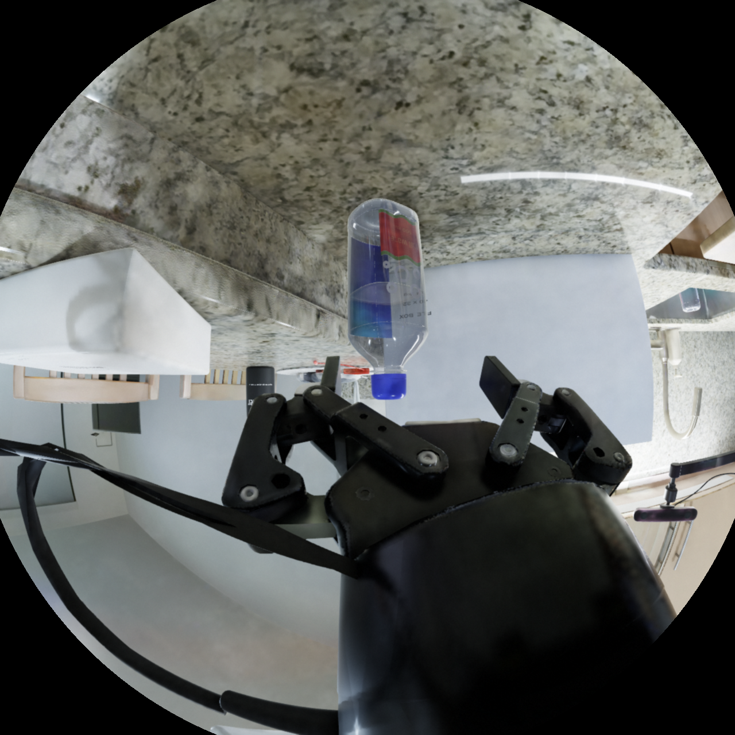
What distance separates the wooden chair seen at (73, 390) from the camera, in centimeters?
40.1 cm

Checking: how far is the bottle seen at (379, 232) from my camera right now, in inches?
8.2 in

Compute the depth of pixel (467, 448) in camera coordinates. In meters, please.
0.084 m

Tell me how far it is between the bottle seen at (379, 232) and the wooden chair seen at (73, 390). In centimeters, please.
79.8 cm

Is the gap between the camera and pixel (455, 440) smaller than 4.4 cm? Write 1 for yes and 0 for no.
0

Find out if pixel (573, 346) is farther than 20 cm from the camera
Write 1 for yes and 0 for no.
1

